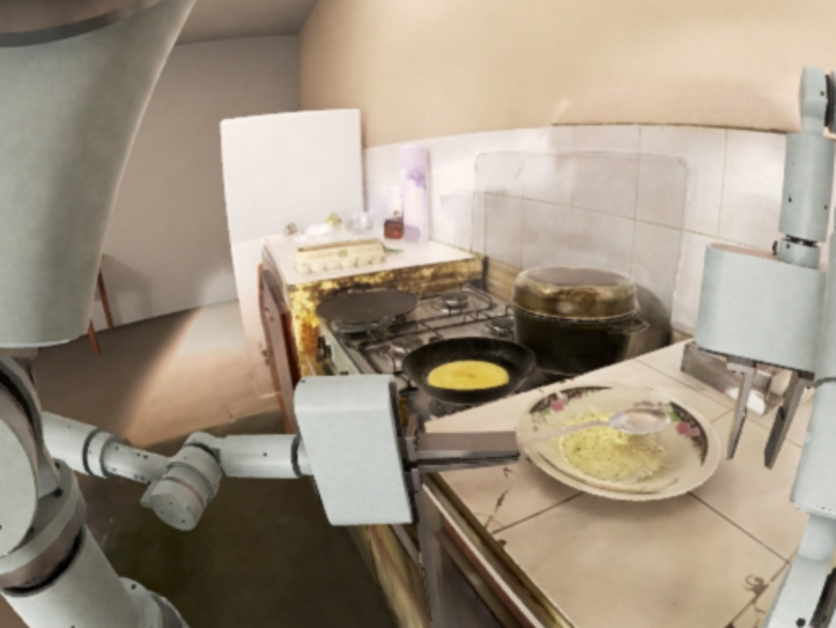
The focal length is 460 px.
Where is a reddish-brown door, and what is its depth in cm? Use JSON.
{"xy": [287, 353], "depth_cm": 129.2}
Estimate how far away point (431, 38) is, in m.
1.421
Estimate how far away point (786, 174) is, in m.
0.274
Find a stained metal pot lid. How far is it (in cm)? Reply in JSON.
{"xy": [586, 285], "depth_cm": 77.0}
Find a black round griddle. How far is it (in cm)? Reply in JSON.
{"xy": [394, 301], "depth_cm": 120.8}
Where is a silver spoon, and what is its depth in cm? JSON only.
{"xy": [656, 418], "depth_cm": 46.7}
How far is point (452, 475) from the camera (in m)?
0.467
